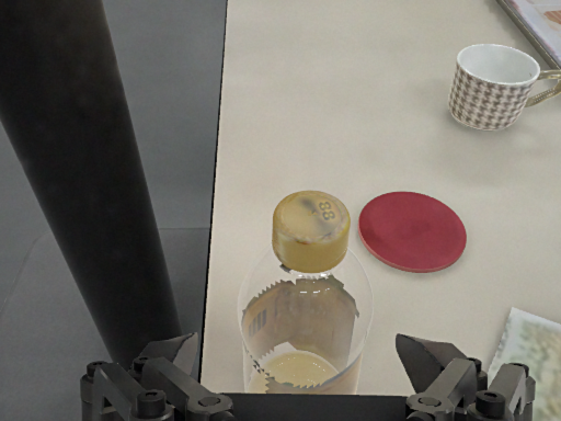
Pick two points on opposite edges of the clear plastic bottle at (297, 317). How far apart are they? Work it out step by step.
Actual size: about 5.8 cm
Edge pixels: (237, 317), (372, 319)
Size in the image = sqrt((372 - 237)^2 + (319 - 317)^2) = 135 px
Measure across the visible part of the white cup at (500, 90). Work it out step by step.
Actual size: about 10.2 cm
Edge pixels: (452, 79), (545, 100)
Size in the image = sqrt((545 - 452)^2 + (100 - 79)^2) = 95 px
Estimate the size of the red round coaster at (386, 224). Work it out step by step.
Actual size: about 8.9 cm
Edge pixels: (358, 218), (465, 245)
Size in the image = sqrt((465 - 358)^2 + (245 - 218)^2) = 110 px
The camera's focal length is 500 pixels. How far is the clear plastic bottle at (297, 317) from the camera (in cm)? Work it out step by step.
Depth = focal length * actual size / size in the image = 500 * 5.8 / 135 = 21.5 cm
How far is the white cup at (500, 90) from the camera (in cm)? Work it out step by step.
Depth = focal length * actual size / size in the image = 500 * 10.2 / 95 = 53.7 cm
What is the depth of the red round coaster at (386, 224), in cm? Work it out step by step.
Depth = focal length * actual size / size in the image = 500 * 8.9 / 110 = 40.5 cm
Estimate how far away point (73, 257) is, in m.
0.64
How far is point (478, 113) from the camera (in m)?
0.50
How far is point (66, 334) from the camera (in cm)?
90.3
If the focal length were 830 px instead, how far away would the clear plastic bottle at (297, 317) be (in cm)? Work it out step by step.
Depth = focal length * actual size / size in the image = 830 * 5.8 / 135 = 35.7 cm
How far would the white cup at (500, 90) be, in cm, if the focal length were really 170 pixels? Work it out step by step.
Depth = focal length * actual size / size in the image = 170 * 10.2 / 95 = 18.3 cm
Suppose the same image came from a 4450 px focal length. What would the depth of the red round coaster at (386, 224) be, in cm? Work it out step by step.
Depth = focal length * actual size / size in the image = 4450 * 8.9 / 110 = 360.0 cm
